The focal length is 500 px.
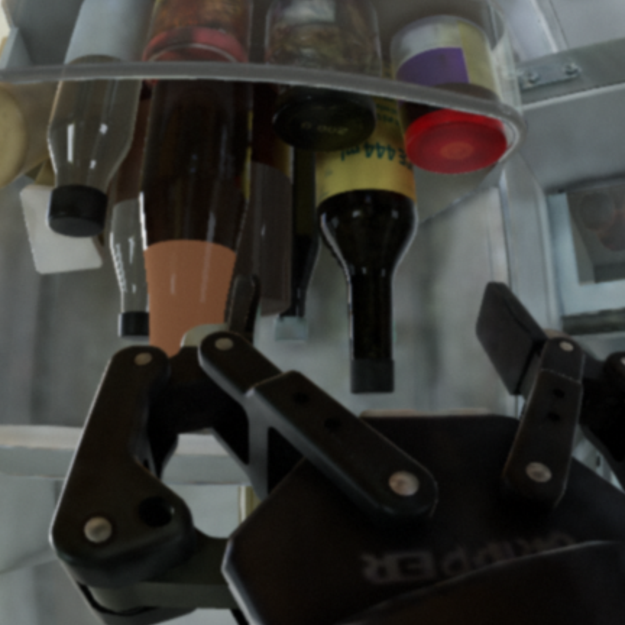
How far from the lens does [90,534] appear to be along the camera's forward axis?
0.068m

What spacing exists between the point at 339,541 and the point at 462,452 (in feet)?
0.107

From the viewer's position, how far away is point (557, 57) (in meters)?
0.431

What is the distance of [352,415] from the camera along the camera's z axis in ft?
0.301

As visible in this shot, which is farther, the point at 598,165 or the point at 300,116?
the point at 598,165

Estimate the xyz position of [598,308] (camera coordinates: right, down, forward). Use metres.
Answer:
(0.352, -0.007, 0.551)

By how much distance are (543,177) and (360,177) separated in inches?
16.38

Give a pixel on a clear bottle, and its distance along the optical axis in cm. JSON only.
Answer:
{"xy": [90, 142], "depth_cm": 22.0}

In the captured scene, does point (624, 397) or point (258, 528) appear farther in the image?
point (624, 397)

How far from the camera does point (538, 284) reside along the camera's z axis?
0.514 m

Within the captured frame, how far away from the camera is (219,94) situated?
23.4cm

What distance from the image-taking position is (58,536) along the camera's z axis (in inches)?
2.63

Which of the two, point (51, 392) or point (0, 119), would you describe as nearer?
point (0, 119)

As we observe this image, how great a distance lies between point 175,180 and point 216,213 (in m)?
0.025

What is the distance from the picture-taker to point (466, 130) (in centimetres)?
26.6

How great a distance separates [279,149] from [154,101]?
9.1 cm

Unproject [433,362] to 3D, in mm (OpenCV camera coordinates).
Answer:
(99, 40, 401)

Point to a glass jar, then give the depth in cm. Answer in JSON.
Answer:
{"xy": [305, 129], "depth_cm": 27.0}

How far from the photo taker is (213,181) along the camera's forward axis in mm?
225
